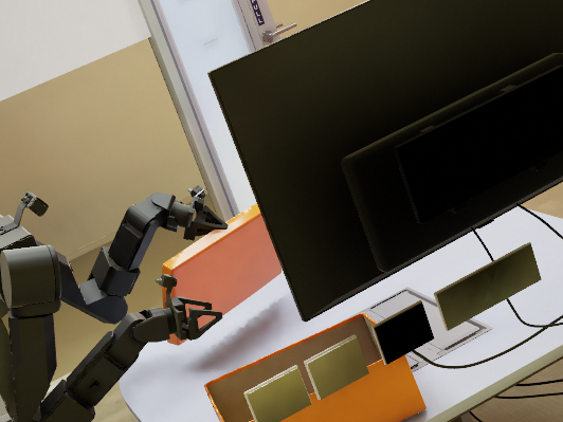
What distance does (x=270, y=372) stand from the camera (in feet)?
8.341

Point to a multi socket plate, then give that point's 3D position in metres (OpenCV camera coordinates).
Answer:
(501, 283), at (0.440, 0.146, 2.343)

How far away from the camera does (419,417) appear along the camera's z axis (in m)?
2.375

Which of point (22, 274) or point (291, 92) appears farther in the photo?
point (22, 274)

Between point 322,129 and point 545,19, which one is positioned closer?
point 322,129

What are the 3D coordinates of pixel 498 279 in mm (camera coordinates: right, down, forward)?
(435, 138, 2339)

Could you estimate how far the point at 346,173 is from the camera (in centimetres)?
224.5

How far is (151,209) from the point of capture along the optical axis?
2.884 meters

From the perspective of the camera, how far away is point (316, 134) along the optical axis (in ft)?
7.284

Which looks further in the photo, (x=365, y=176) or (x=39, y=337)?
(x=39, y=337)

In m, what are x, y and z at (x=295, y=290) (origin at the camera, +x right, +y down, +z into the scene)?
(0.028, 0.154, 2.255)

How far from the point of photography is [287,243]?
2231 millimetres

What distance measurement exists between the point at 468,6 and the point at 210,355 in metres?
1.171

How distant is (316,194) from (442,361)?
566 millimetres

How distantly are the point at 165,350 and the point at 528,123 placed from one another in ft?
4.213

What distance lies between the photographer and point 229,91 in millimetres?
2146

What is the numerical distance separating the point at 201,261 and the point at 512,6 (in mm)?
984

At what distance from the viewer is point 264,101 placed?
2.165 metres
